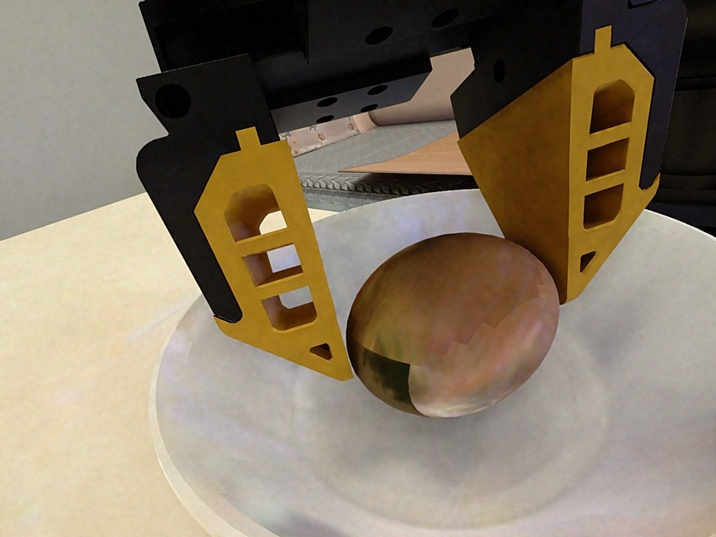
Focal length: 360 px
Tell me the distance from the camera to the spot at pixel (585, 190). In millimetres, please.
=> Around 85 mm.
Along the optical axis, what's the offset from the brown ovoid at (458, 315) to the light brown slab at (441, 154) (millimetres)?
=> About 657 mm further away.
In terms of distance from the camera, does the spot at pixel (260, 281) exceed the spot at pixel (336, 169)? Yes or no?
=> no
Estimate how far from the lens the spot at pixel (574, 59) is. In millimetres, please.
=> That's 72 mm.
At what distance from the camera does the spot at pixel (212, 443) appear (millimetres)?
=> I'd estimate 91 mm.
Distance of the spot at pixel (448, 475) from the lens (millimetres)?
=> About 107 mm.
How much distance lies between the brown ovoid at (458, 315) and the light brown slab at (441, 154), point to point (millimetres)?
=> Looks like 716 mm.
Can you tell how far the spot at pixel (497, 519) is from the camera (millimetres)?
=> 92 mm.
